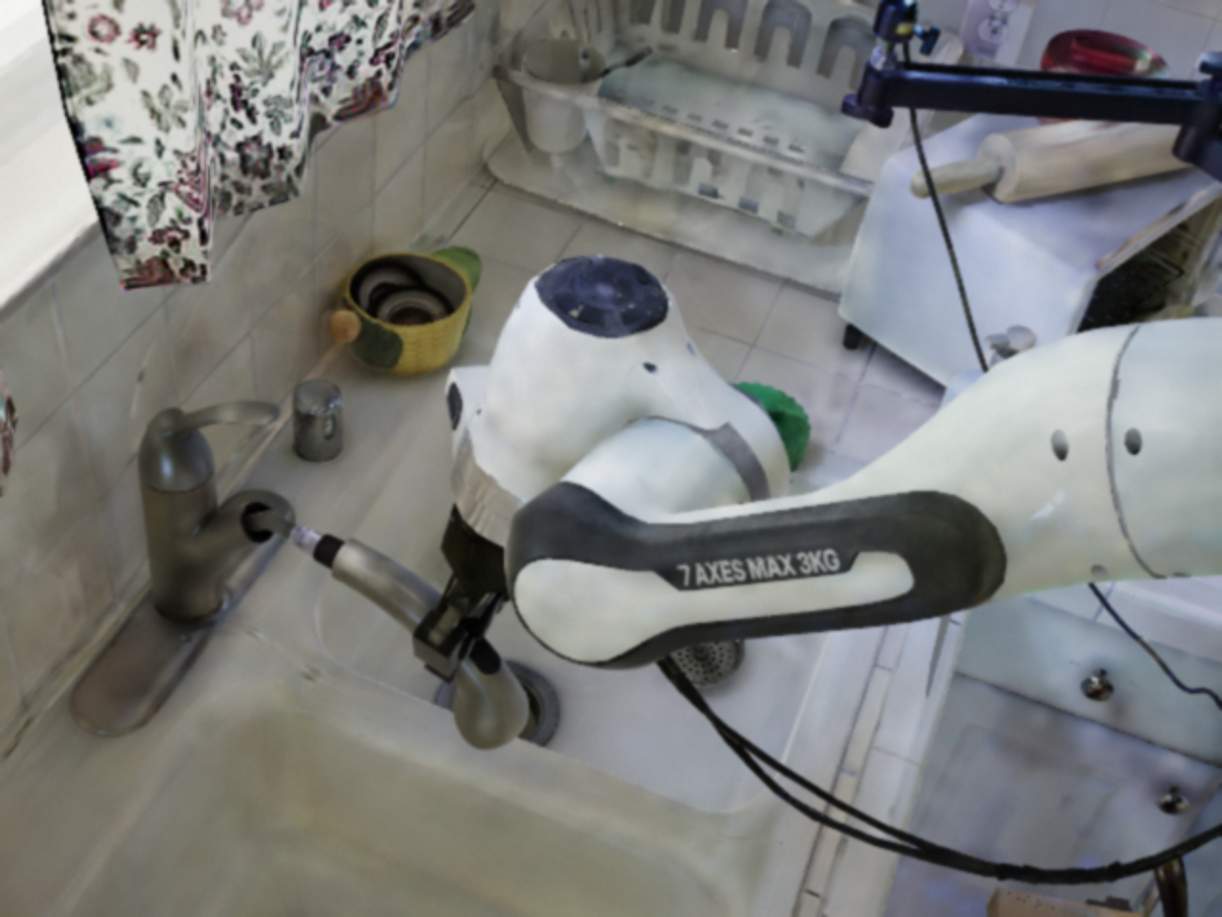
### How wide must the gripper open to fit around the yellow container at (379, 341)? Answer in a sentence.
For the yellow container at (379, 341), the width is 0.12 meters.

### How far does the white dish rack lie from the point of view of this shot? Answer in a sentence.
The z-distance from the camera to the white dish rack is 1.80 meters.

